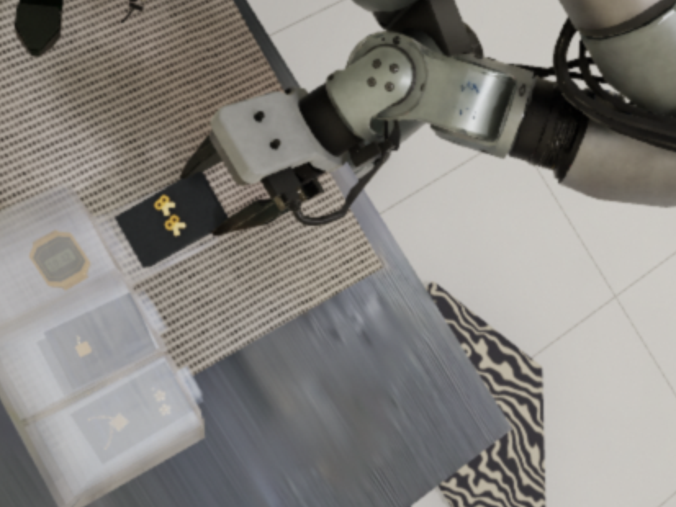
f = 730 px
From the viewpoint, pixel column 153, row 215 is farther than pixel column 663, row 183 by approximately 125 millimetres.
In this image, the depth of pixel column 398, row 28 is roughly 740 millimetres.
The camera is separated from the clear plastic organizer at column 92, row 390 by 463 millimetres.
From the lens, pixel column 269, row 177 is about 459 millimetres away.
